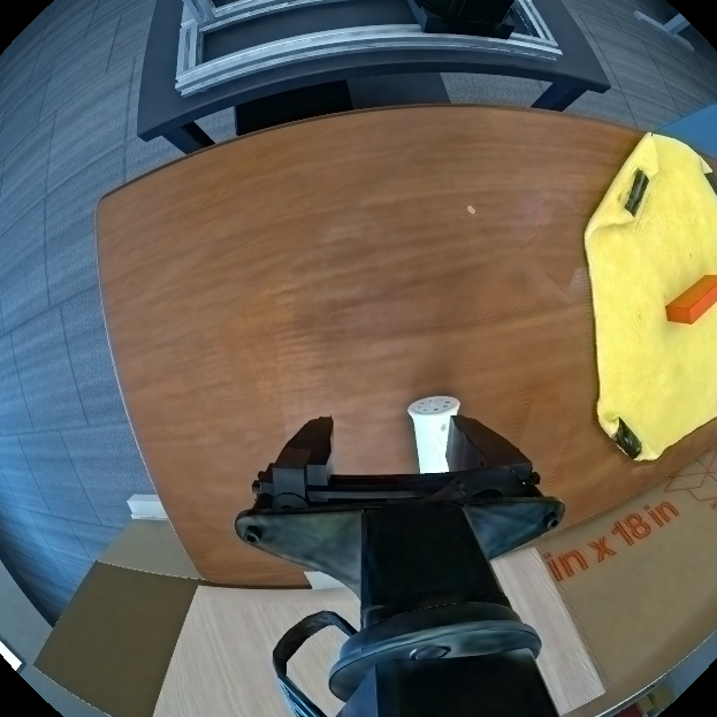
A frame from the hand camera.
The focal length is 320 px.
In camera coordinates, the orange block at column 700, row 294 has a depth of 6.0 inches.
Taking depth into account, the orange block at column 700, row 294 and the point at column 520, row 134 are 7.8 inches apart.
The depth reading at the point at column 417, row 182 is 6.6 inches.
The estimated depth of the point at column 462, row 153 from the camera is 6.4 inches.
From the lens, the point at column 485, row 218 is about 6.7 inches away.
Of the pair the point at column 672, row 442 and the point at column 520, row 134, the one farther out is the point at column 672, row 442.
